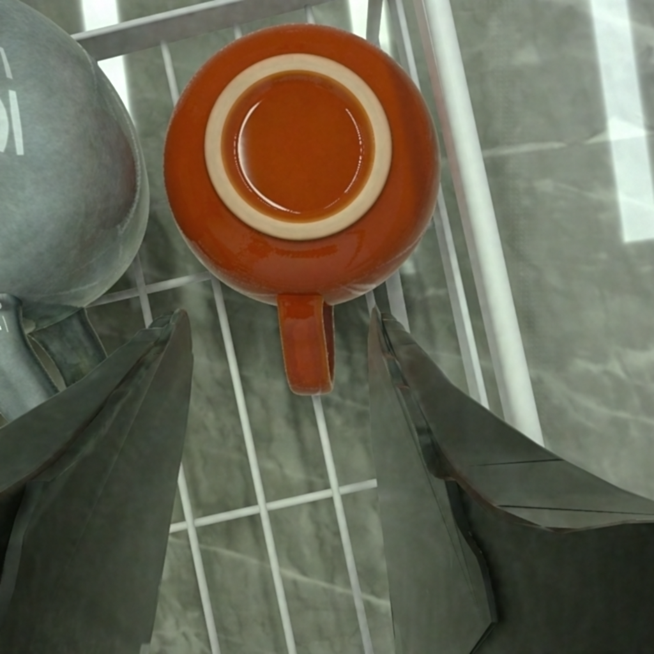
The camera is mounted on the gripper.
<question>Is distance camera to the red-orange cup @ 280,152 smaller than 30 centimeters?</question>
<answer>Yep</answer>
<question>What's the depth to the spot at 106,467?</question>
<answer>9.3 centimeters</answer>
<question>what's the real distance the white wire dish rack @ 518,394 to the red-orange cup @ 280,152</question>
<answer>9.3 centimeters</answer>
